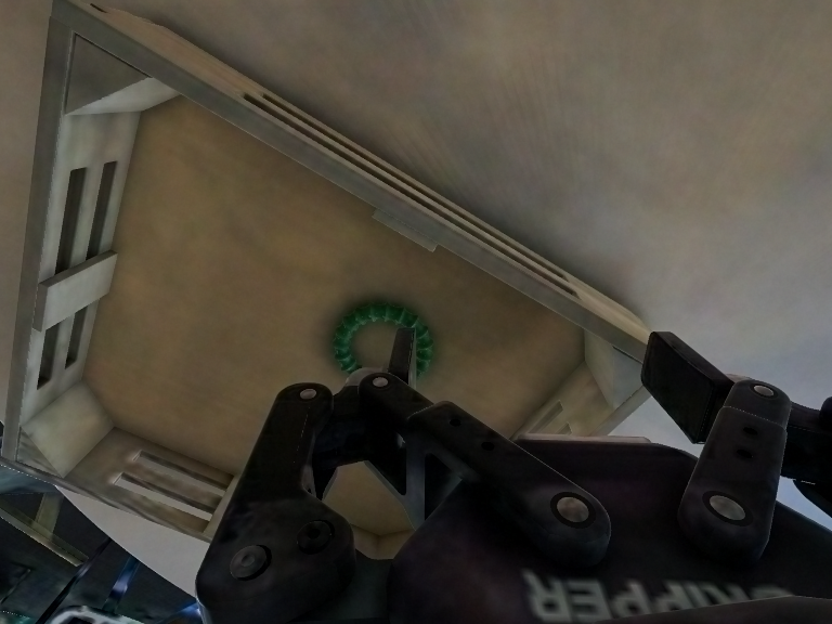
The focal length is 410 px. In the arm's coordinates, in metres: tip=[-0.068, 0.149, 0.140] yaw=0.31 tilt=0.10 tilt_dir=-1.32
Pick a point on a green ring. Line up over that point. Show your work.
Green ring: pixel (421, 345)
Going straight down, the gripper lands at: (499, 267)
Offset right in the picture: about -0.045 m
Offset up in the picture: about -0.048 m
Picture right, in the arm's axes = (cos(yaw), sin(yaw)) = (cos(0.31), sin(0.31)) = (0.952, 0.305)
Picture up, in the arm's axes = (-sin(yaw), cos(yaw)) = (-0.305, 0.952)
Move = offset right * picture right + offset up * picture up = -0.045 * (0.952, 0.305) + (-0.048) * (-0.305, 0.952) = (-0.028, -0.059) m
New position = tip + move = (-0.068, 0.149) + (-0.028, -0.059) = (-0.096, 0.090) m
Distance to move = sqrt((-0.028)^2 + (-0.059)^2) = 0.065 m
Lined up before the move (within 0.02 m)? 0.065 >= 0.02, so no
